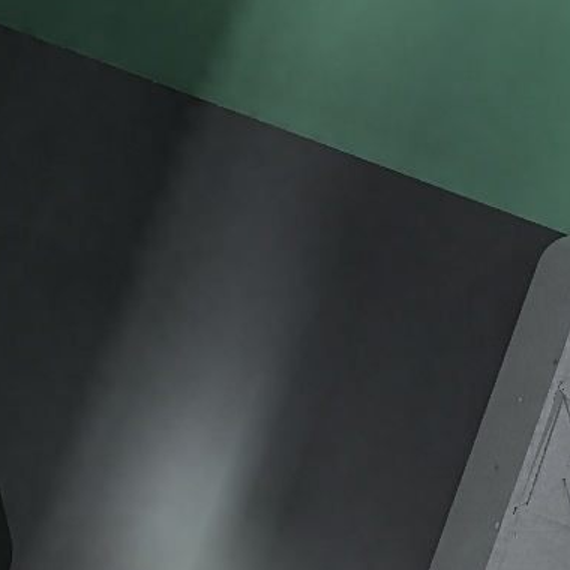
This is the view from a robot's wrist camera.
How far off is the spot at (x=426, y=552) from whoever took this picture?
A. 961 millimetres
B. 590 millimetres
C. 362 millimetres
Answer:
A. 961 millimetres
Find the distance between the spot at (x=365, y=90) and the camera.
A. 993 millimetres
B. 1605 millimetres
Answer:
A. 993 millimetres
I want to know how far the spot at (x=357, y=192) is from the spot at (x=207, y=285).
A. 52 millimetres
B. 221 millimetres
C. 107 millimetres
Answer:
B. 221 millimetres
